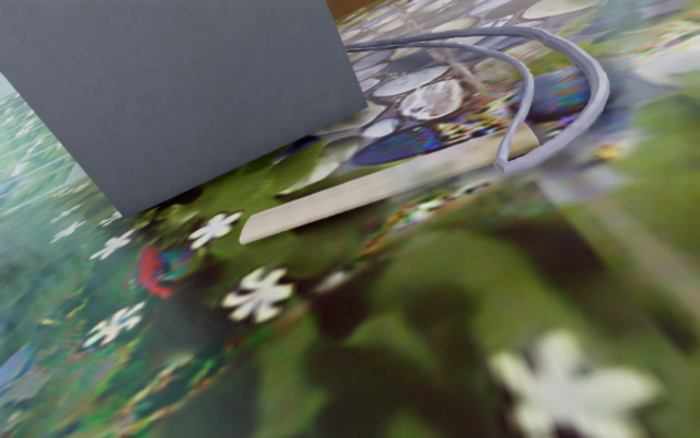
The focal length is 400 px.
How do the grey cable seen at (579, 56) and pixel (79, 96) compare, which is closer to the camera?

the grey cable seen at (579, 56)

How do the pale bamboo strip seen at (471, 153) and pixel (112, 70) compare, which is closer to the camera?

the pale bamboo strip seen at (471, 153)

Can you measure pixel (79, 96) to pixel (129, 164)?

0.036 meters

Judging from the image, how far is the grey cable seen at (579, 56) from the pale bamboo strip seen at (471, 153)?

0.060 meters

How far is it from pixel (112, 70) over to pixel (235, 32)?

0.057 meters

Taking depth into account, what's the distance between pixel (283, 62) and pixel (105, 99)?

0.083 meters

